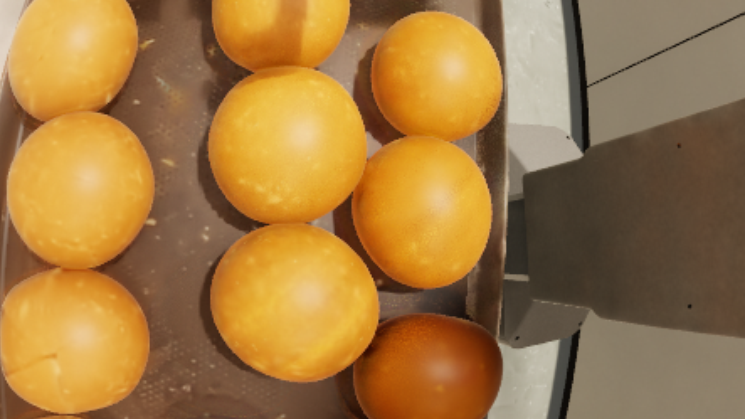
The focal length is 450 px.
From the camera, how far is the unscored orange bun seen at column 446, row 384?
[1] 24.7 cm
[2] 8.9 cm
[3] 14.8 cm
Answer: 1
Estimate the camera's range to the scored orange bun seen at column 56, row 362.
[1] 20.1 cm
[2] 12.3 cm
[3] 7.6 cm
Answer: 1
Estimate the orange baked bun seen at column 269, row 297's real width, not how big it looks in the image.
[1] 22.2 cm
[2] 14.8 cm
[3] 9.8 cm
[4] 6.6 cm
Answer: 3
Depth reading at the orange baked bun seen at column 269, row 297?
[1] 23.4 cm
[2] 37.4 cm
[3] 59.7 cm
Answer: 1
